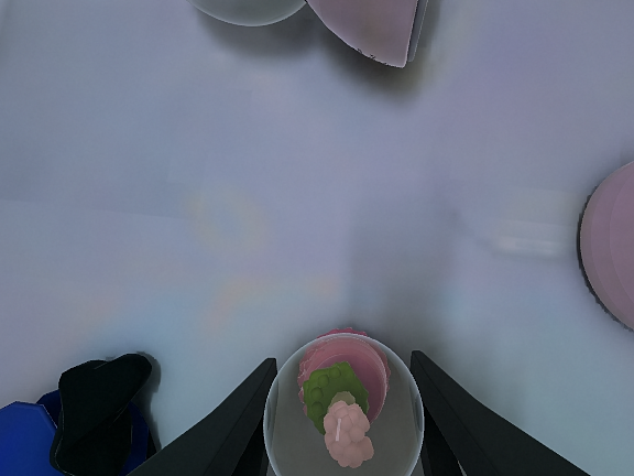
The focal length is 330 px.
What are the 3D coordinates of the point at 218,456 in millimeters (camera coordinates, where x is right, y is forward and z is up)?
(-18, 64, -40)

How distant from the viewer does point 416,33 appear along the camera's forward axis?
0.11m

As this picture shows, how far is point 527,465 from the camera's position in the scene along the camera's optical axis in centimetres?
5.0

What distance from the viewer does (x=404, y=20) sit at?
0.10 meters

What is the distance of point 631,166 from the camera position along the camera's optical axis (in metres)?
0.13

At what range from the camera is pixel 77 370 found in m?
0.14

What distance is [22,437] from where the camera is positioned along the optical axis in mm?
125

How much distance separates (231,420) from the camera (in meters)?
0.07

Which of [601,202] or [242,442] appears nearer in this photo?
[242,442]

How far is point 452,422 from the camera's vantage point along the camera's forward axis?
6.8 cm

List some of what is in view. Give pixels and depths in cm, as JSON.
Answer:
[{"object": "small snow globe", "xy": [307, 415], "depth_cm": 7.8}]

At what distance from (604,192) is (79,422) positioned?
220 millimetres

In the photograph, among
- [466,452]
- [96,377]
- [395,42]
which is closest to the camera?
[466,452]

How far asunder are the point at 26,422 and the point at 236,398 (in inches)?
3.72

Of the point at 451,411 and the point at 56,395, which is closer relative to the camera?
the point at 451,411

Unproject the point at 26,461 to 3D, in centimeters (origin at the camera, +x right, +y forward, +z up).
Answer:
(-9.5, 12.2, -7.4)

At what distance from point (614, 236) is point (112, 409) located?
199 millimetres
